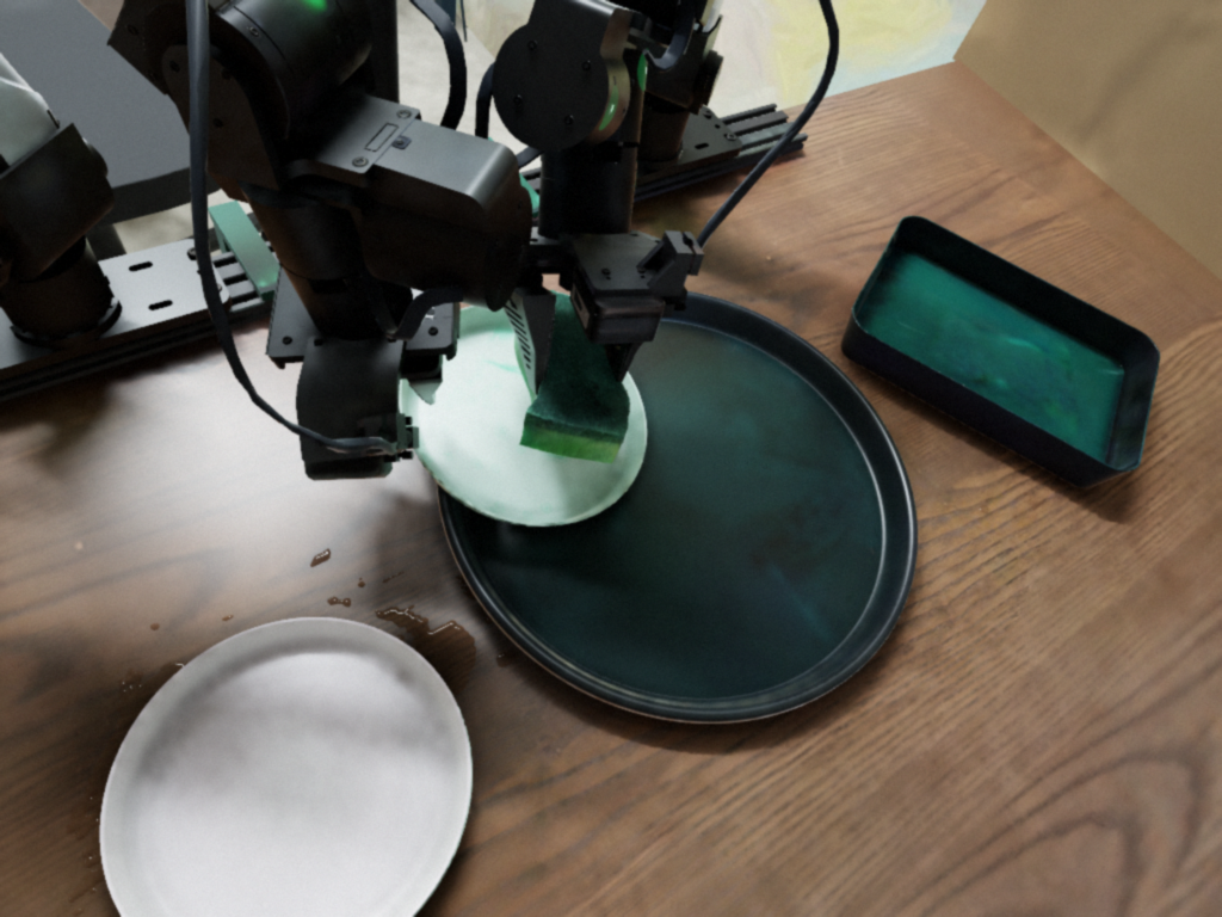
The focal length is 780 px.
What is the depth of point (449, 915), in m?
0.429
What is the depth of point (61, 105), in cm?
103.4
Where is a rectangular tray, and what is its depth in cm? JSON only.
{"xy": [1060, 387], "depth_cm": 72.4}
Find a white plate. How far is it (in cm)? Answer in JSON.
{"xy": [370, 762], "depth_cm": 45.2}
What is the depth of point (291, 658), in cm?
47.2
